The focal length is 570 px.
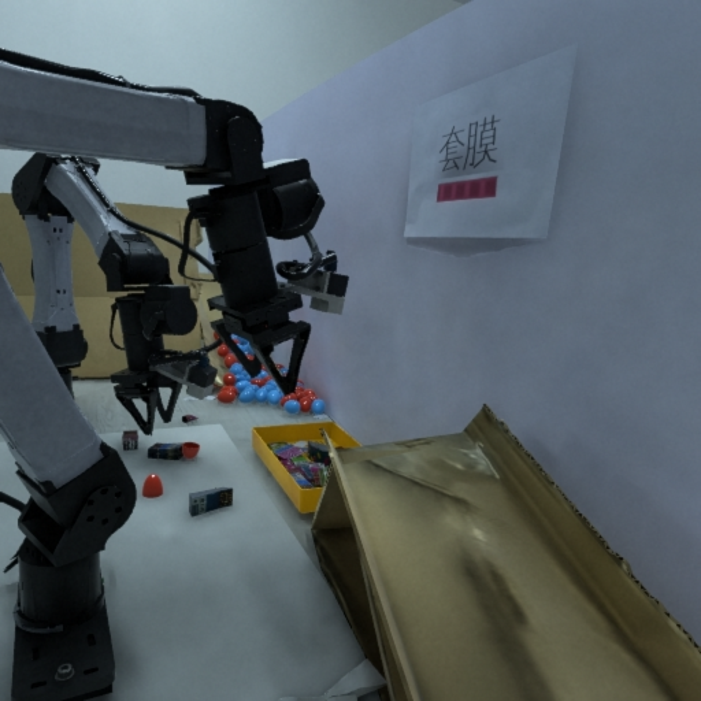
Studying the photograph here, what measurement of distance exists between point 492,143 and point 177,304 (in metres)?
0.467

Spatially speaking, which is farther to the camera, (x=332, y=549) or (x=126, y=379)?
(x=126, y=379)

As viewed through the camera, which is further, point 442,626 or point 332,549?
point 332,549

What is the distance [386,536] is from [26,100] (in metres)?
0.416

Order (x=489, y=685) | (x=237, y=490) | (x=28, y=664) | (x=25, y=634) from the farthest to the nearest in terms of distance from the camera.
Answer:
(x=237, y=490) > (x=25, y=634) > (x=28, y=664) > (x=489, y=685)

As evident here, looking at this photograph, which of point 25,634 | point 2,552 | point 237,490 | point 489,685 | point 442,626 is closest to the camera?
point 489,685

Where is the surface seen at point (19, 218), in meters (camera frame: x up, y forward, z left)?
(0.293, 1.261, 0.733)

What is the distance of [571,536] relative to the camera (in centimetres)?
45.3

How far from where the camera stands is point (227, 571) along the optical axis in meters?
0.610

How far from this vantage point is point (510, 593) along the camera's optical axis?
1.388 ft

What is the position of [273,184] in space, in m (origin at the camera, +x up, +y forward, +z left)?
(0.166, 0.568, 0.077)

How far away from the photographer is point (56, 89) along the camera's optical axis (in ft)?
1.313

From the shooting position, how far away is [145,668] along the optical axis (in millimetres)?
469

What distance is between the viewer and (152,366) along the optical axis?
84.9cm

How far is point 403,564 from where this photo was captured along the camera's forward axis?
44.5cm

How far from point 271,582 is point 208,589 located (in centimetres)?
6.4

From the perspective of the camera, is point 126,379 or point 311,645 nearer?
point 311,645

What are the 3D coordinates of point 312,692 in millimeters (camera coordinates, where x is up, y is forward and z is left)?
(-275, 459, 30)

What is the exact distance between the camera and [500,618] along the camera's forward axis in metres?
0.406

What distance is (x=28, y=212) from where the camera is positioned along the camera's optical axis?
3.073ft

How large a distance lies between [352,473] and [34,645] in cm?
29.2

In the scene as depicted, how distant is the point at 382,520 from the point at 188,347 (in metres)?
0.993

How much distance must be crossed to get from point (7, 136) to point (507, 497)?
0.480 m
